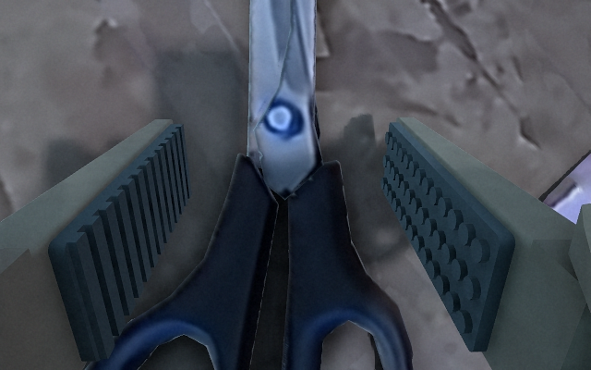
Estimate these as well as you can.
How much should the end effector move right or left, up or down, and forward or back to get to point (322, 104)? Report lengths in centimetres.
Answer: right: 1.2, up: 0.7, forward: 2.8
How much should the end effector move right or left, up or down, and forward or back to get to point (188, 105)? Report lengths in centimetres.
Answer: left: 3.1, up: 0.7, forward: 2.7
How much should the end effector move right or left, up or down, and forward or back to get to point (54, 11)? Report lengths in centimetres.
Answer: left: 7.4, up: 3.4, forward: 4.4
